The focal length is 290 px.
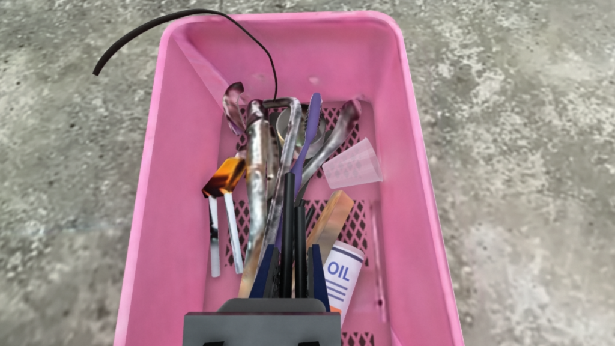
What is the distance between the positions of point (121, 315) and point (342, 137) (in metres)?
0.249

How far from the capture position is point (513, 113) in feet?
1.192

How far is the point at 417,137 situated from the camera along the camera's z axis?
21.0 centimetres

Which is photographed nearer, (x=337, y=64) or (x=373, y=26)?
(x=373, y=26)

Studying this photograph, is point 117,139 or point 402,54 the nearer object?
point 402,54

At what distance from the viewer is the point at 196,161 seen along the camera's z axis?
0.276 m

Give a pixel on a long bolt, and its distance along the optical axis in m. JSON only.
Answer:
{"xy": [284, 264], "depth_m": 0.160}

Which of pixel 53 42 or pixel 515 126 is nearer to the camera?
pixel 515 126

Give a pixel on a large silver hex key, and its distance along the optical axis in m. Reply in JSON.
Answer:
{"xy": [278, 191], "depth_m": 0.281}

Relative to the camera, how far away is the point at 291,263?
6.36 inches

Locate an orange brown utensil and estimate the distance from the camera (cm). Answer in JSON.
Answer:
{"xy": [232, 171], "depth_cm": 30.2}

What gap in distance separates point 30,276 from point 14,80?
266mm

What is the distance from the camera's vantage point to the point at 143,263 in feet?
0.616

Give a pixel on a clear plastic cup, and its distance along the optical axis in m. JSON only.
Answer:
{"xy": [351, 165], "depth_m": 0.293}

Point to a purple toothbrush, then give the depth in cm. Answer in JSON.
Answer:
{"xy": [314, 115], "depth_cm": 29.8}

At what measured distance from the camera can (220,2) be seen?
1.415 feet

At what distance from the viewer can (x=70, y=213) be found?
317mm

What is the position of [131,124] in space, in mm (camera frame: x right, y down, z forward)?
(-219, -60, 357)

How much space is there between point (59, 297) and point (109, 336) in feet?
0.219

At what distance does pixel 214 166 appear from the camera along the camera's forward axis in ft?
1.068

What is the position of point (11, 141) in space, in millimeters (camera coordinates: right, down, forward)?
(-360, -38, 349)

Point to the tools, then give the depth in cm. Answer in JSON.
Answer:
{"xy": [262, 134], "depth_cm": 31.6}

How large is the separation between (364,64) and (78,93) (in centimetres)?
36.5
